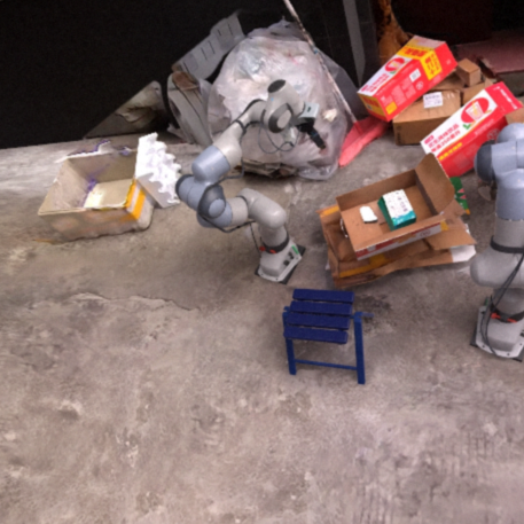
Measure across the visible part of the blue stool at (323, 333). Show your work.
True size ≈ 27.7 cm
Edge pixels: (284, 329), (362, 338)
Size in the image = sqrt((362 - 284)^2 + (338 - 329)^2) = 79 px
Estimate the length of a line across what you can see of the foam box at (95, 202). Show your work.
True size ≈ 49.7 cm
Edge pixels: (89, 155), (101, 237)
Size in the image = sqrt((101 - 89)^2 + (237 - 155)^2) = 83 px
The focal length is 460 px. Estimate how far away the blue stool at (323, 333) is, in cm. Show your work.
Depth = focal length * true size / size in the image = 460 * 27.7 / 79 = 161.3 cm
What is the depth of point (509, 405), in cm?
151.9
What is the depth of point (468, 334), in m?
1.688
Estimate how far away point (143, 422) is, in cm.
192.0
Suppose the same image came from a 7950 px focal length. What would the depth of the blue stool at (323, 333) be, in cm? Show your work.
Depth = focal length * true size / size in the image = 7950 * 27.7 / 79 = 2787.5 cm
